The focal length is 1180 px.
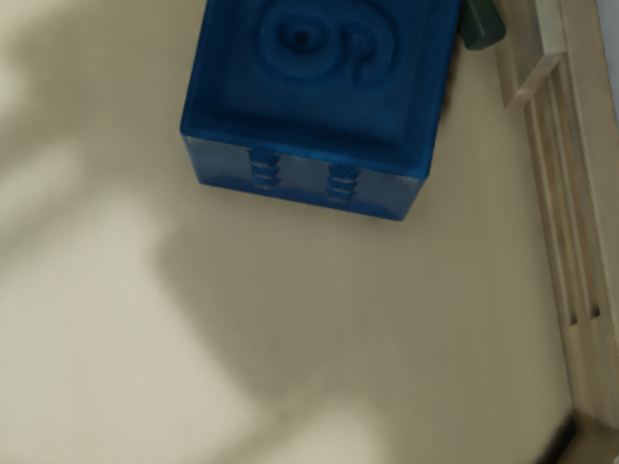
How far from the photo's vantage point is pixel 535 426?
0.981 feet

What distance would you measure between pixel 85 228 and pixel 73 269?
11mm

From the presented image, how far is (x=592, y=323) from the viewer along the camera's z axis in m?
0.271

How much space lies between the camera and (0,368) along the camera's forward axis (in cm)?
29.8

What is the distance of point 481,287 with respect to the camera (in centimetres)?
30.5

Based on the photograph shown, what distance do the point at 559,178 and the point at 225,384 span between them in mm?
98

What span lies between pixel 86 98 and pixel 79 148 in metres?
0.013

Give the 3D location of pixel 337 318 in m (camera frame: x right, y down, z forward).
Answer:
(0.007, 0.022, 0.302)

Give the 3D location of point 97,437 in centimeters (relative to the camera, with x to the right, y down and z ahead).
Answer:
(-5.3, 5.1, 29.6)

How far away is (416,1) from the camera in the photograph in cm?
26.3

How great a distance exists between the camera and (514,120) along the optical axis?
0.312 meters

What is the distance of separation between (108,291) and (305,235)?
5.2 cm

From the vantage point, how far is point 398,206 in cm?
29.0

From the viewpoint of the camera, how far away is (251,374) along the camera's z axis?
30.0 cm
